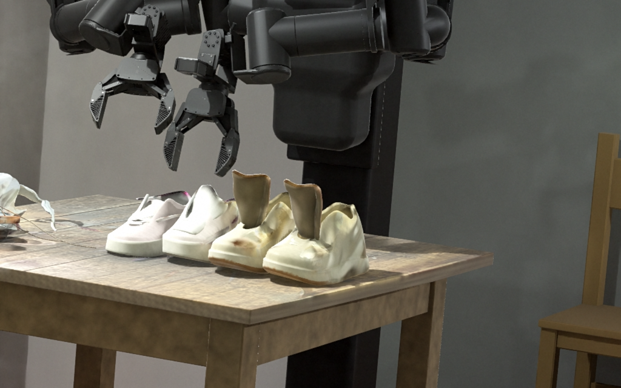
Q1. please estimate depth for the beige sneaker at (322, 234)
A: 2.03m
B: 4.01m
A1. B

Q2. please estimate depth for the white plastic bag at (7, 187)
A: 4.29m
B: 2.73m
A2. A

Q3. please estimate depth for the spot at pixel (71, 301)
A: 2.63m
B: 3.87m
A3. B

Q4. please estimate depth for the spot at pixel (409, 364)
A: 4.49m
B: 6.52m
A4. A

